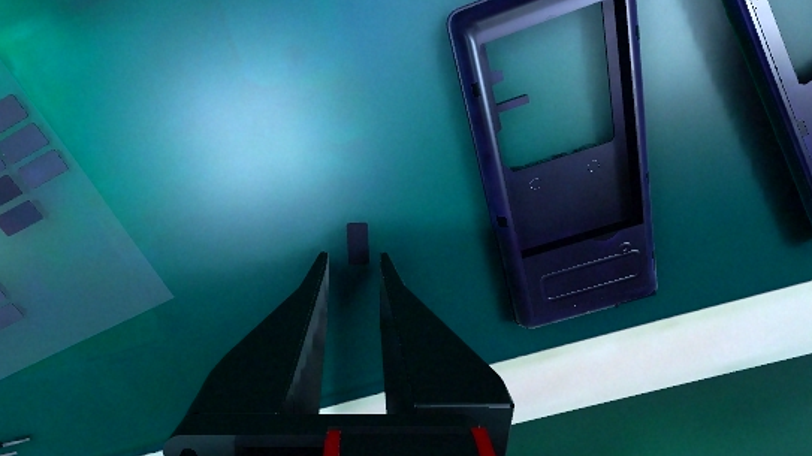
Query: Tell me the sideways distance I'd have to cover to line up with the white strip at x=752, y=335. Measure in centimetres.
Result: right: 17.4
Query: Quick one: lateral offset from the jaws to the spot at pixel x=712, y=72? Measure in centimetres.
Result: right: 12.2
Query: Please report the distance between the fingertips and the spot at pixel x=211, y=71. Measure in centimetres.
Result: 9.2
Query: how far do the fingers have to go forward to get to the white strip at x=752, y=335
Measure in centimetres.
Result: 0.7
Query: The spot at pixel x=712, y=72 — depth? Measure in centimetres.
Result: 13.7
